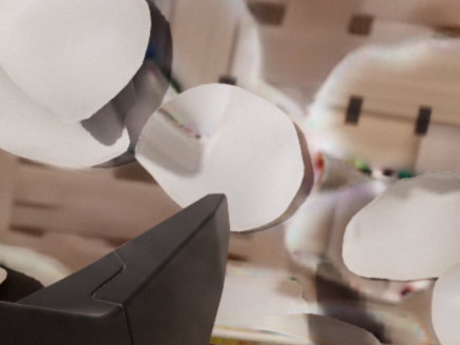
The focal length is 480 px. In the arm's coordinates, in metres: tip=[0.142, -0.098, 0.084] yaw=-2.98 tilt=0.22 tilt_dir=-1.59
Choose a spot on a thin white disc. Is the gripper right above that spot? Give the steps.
Thin white disc: at (76, 24)
Where the gripper would land: (331, 178)
Offset right in the image ≈ -0.069 m
Offset up in the image ≈ 0.047 m
Image right, in the arm's axes = (cos(yaw), sin(yaw)) = (cos(-2.98), sin(-2.98)) = (-0.987, -0.161)
Image up, in the arm's axes = (-sin(yaw), cos(yaw)) = (0.161, -0.987)
Move = offset right * image right + offset up * image up = -0.069 * (-0.987, -0.161) + 0.047 * (0.161, -0.987) = (0.076, -0.035) m
Goal = tip + move = (0.142, -0.098) + (0.076, -0.035) = (0.218, -0.133) m
Distance to move = sqrt(0.076^2 + (-0.035)^2) = 0.084 m
Lined up (within 0.02 m)? 0.084 >= 0.02, so no
